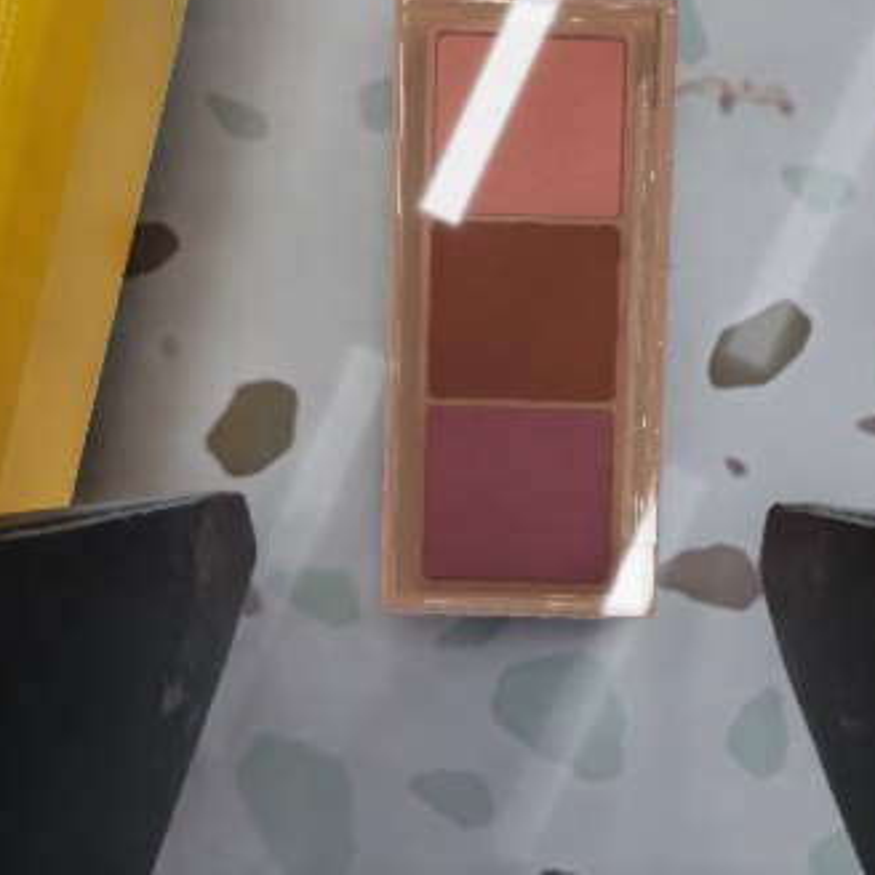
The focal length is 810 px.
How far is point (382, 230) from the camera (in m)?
0.143
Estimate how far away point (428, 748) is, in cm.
14.8
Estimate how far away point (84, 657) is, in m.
0.066
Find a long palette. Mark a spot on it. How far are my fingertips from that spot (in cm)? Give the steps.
Where the fingertips would meet: at (498, 488), depth ≈ 10.4 cm
Long palette: at (550, 260), depth ≈ 13.3 cm
Ahead = object depth − fingertip depth = 13.3 − 10.4 = 2.9 cm
Right of the fingertips ≈ 0.9 cm
Down from the fingertips ≈ -3.4 cm
Total distance = √(ahead² + right² + down²) = √(2.9² + 0.9² + (-3.4)²) = 4.6 cm
